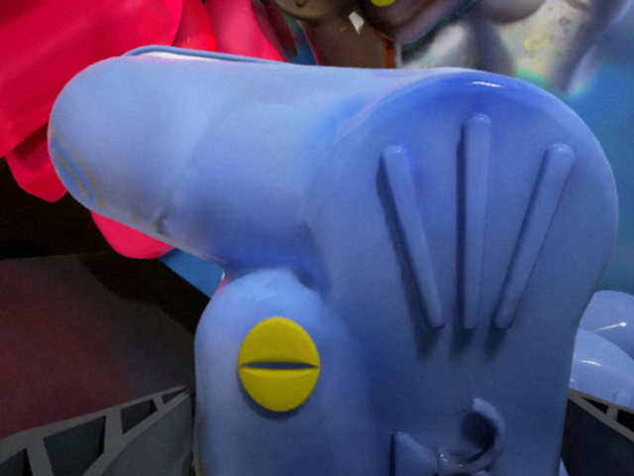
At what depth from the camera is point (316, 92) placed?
93mm

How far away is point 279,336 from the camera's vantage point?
9.1 centimetres

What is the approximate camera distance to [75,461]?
0.09 metres

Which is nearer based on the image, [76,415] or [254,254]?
[254,254]

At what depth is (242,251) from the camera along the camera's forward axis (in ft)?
0.32

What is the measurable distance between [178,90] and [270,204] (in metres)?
0.02

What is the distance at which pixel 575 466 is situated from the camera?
98 millimetres

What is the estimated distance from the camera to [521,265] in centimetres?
8.6

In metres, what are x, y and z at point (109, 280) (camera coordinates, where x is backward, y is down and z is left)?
(-0.327, 0.021, 0.105)

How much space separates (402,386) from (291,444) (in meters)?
0.02

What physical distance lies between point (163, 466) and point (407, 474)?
0.04 m

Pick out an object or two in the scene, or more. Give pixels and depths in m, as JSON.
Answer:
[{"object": "blue toy", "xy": [453, 353], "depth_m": 0.093}]

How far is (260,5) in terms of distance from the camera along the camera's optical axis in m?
0.27

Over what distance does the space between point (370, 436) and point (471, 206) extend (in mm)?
39

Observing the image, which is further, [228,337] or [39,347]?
[39,347]

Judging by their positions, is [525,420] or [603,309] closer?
[525,420]

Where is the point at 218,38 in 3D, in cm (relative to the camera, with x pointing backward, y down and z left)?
(-26.7, -8.2, 4.1)

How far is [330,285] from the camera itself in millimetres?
91
